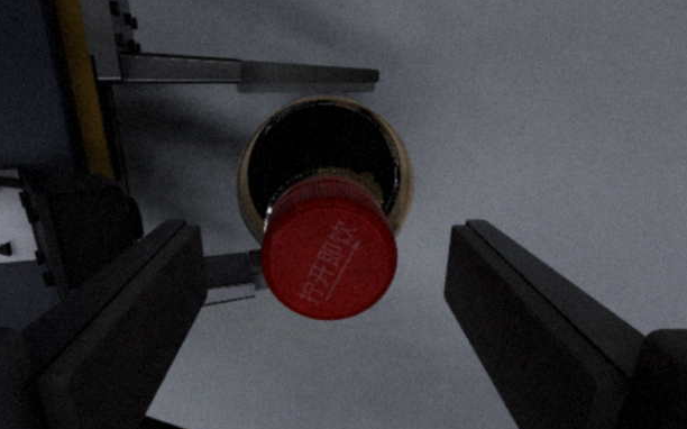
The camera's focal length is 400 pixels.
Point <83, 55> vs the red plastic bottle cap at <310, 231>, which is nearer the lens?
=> The red plastic bottle cap at <310, 231> sits closer.
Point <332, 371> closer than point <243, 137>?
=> No.
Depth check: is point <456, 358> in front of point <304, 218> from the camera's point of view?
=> No.
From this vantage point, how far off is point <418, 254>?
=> I'd estimate 10.4 inches.
